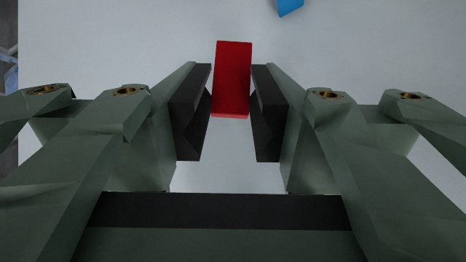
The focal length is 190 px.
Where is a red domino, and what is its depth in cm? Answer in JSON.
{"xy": [236, 57], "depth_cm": 10.9}
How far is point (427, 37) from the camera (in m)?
0.126
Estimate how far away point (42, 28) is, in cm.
27.7
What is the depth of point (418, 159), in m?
0.117
